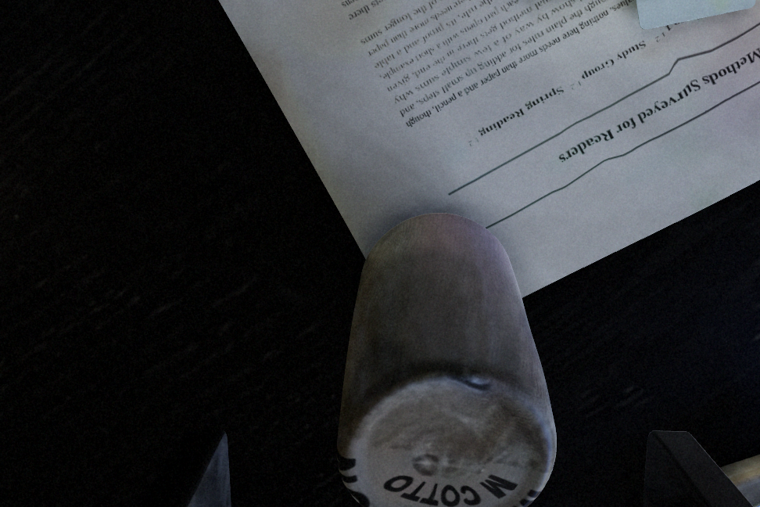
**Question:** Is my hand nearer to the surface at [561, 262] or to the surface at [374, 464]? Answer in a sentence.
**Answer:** Weighing the surface at [561, 262] against the surface at [374, 464], the one closer to the hand is the surface at [374, 464].

